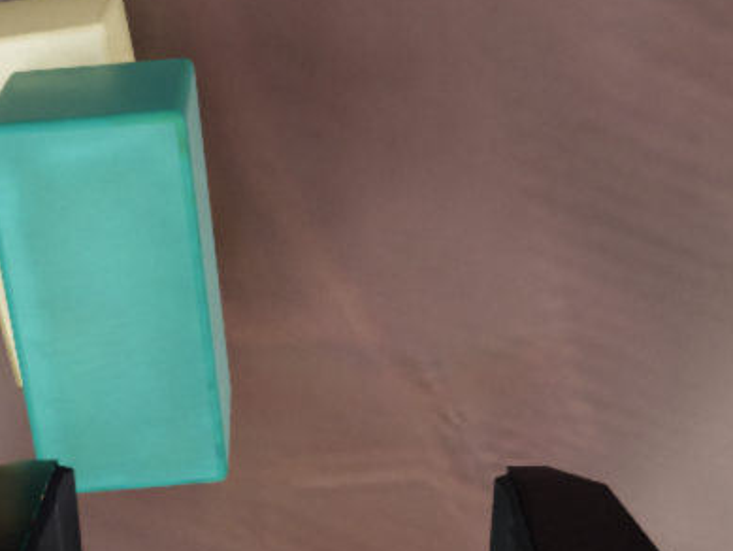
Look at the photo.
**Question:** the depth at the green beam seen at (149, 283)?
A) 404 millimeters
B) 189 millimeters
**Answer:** B)

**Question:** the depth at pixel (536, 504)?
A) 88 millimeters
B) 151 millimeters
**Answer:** B)

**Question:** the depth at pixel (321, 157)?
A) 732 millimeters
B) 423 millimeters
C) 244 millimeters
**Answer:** C)

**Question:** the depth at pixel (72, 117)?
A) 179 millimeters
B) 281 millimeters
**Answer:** A)

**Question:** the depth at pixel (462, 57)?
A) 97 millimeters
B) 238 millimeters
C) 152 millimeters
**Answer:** B)

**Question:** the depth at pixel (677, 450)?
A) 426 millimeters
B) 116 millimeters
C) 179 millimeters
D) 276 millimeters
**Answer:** D)

